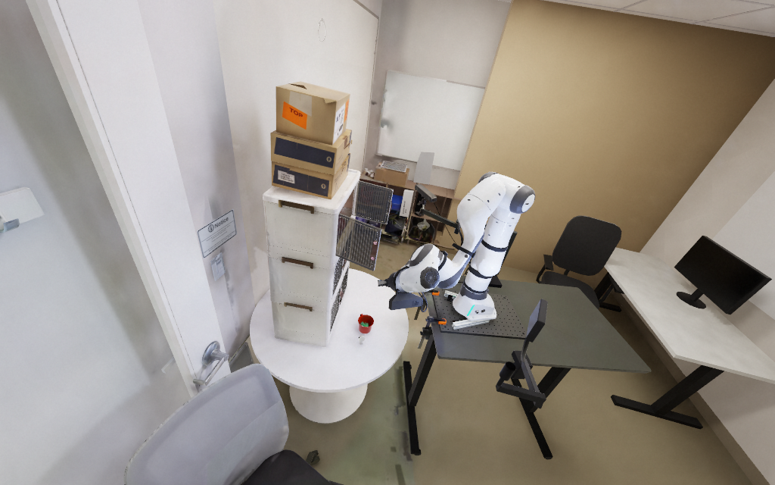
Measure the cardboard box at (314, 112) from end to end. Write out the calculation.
True span ≈ 29.1 cm
Edges: (276, 103), (346, 120)
Span in the image = √((346 - 276)² + (120 - 103)²) = 72 px
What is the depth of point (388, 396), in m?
2.054
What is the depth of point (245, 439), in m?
1.062
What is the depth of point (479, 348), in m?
1.308
